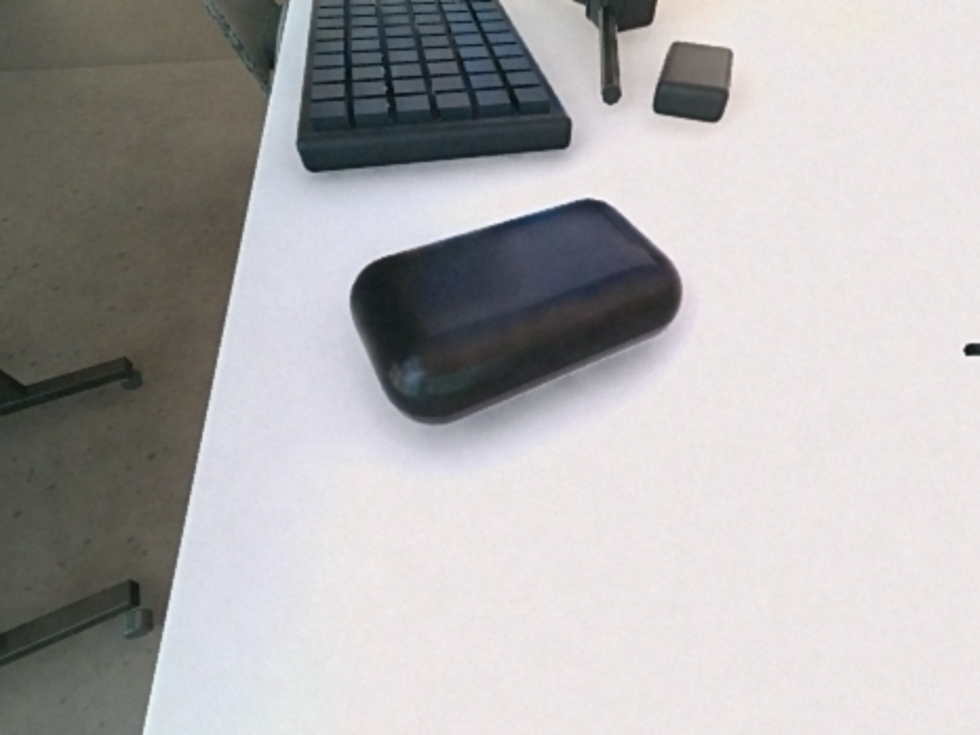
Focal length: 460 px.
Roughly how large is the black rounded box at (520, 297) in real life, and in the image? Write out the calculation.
Physical span ≈ 9.0 cm
Endpoints: (371, 360), (651, 242)
Span in the image = sqrt((651 - 371)^2 + (360 - 242)^2) = 304 px
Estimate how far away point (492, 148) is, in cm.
22.6
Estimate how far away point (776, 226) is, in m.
0.206
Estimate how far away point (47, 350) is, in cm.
113.1
